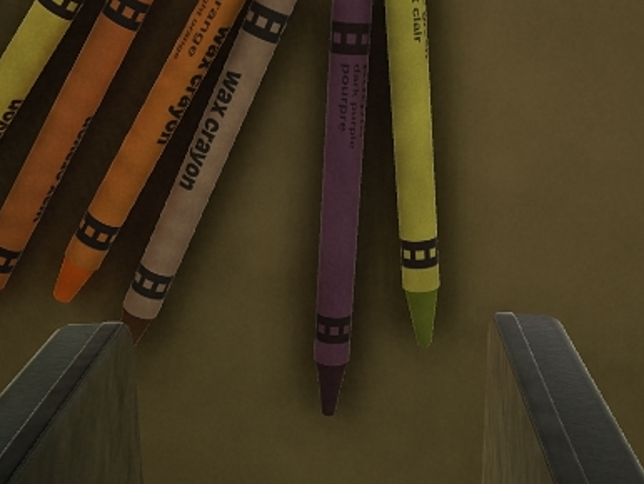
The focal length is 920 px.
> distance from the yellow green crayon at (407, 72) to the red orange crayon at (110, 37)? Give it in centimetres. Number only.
5.9
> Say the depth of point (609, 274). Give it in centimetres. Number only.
19.6
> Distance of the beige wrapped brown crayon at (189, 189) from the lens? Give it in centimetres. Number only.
19.1
